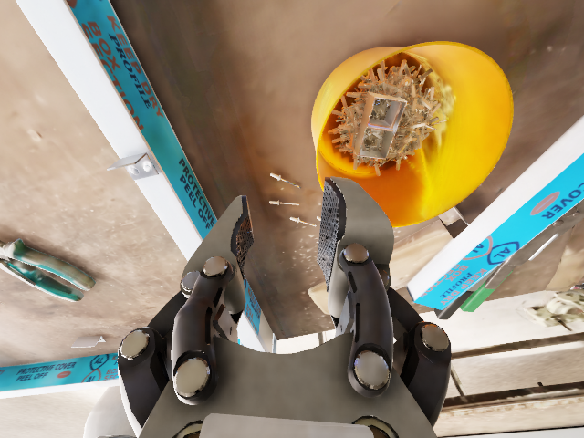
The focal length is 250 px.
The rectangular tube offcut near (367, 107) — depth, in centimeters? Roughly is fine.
About 20 cm.
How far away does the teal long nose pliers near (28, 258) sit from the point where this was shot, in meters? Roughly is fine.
About 0.31 m.
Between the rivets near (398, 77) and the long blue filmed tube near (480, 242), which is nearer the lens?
The rivets.
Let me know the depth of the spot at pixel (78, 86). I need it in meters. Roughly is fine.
About 0.17 m.
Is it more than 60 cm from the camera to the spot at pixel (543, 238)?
No.
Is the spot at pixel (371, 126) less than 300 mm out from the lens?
Yes.
